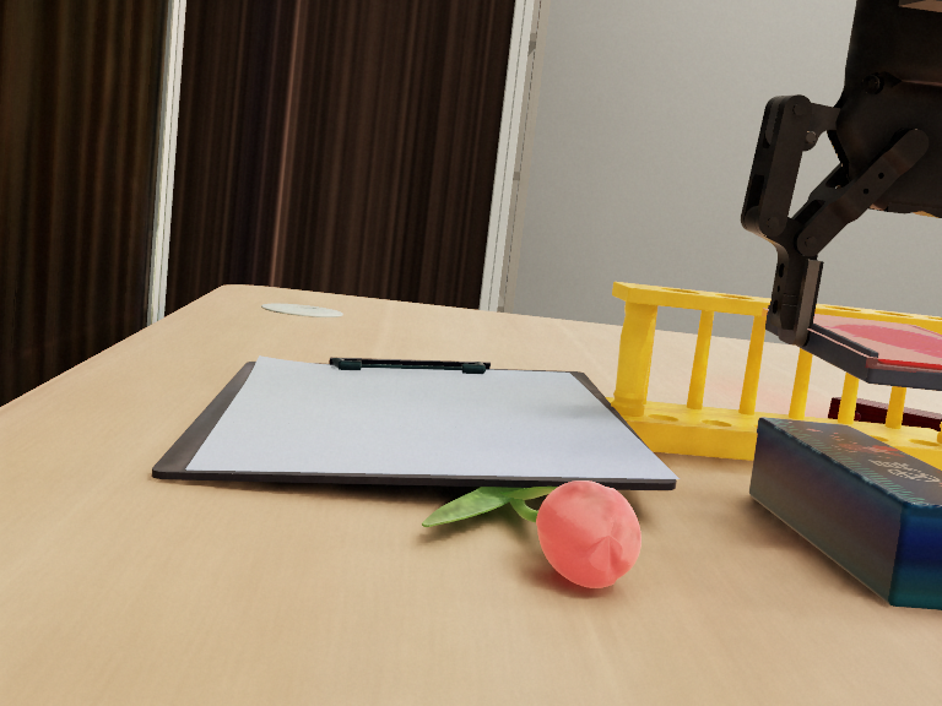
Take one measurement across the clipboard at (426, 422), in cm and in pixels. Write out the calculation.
Real size ≈ 22.0 cm
Opposite edges: (197, 417), (630, 427)
Size in pixels = sqrt((630 - 197)^2 + (427 - 417)^2) = 433 px
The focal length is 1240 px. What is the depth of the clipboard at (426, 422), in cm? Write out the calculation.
Distance = focal length * real size / size in pixels = 1240 * 22.0 / 433 = 63.0 cm
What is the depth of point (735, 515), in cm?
56.7
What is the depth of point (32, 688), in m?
0.31
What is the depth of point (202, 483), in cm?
51.5
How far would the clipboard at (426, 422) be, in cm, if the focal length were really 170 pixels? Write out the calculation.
Distance = focal length * real size / size in pixels = 170 * 22.0 / 433 = 8.6 cm
